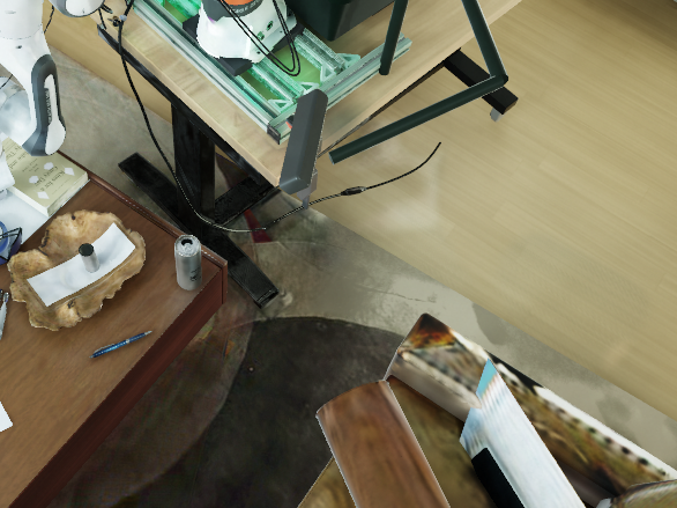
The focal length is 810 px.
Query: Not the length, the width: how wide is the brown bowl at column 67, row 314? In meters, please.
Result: 0.3 m
